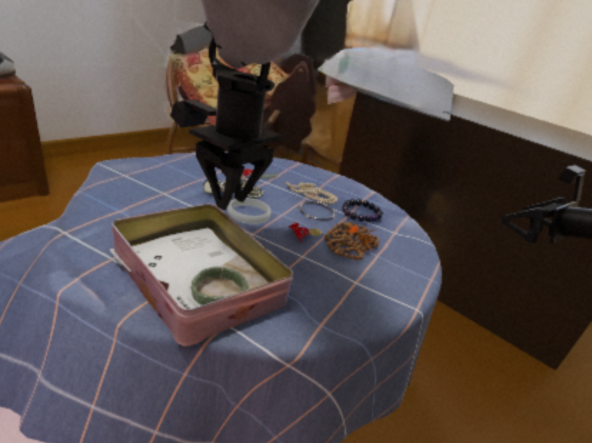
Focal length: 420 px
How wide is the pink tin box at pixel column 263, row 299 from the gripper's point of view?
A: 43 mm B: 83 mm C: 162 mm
C
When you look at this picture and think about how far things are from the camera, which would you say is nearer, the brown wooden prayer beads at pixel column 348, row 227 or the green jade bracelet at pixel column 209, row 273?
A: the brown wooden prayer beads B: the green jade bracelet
B
